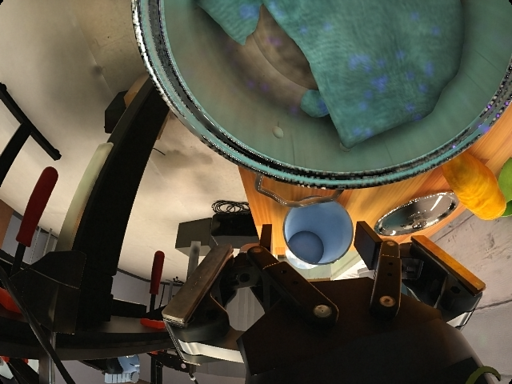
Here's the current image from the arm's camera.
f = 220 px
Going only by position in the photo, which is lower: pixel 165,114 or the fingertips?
The fingertips are lower in the photo.
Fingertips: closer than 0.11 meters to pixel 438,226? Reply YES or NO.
NO
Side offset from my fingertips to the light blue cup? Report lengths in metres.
Should be 0.016 meters to the right.
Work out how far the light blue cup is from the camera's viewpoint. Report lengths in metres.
Looks like 0.169 meters.
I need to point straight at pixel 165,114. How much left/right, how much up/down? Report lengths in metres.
Just 0.278 meters to the left and 0.124 meters up.
